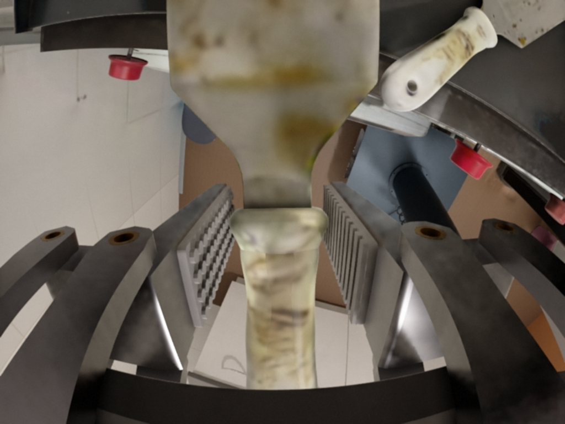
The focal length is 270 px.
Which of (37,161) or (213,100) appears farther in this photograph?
(37,161)

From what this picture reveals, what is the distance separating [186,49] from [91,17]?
0.270 m

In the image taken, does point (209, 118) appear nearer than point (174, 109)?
Yes

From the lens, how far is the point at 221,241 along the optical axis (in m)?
0.082

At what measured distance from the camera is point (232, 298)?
172.2cm

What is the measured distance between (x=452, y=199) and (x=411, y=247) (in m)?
1.293

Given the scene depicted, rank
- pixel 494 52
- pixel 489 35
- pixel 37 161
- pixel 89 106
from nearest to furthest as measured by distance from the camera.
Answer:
pixel 489 35 < pixel 494 52 < pixel 37 161 < pixel 89 106

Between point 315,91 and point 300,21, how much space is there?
0.027m

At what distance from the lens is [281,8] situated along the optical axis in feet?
0.238

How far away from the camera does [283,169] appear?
91 millimetres

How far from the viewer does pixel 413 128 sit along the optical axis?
1.348ft

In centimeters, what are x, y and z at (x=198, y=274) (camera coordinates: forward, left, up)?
(5.4, 1.8, -1.3)

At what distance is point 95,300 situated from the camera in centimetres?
2.4

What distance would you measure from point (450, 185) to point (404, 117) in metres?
0.839

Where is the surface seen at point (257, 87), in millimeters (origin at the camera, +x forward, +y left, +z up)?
(87, 9, 44)

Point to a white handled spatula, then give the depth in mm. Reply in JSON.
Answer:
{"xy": [415, 70], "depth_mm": 131}

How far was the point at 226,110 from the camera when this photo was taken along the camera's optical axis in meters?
0.088

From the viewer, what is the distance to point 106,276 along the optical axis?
1.14 inches
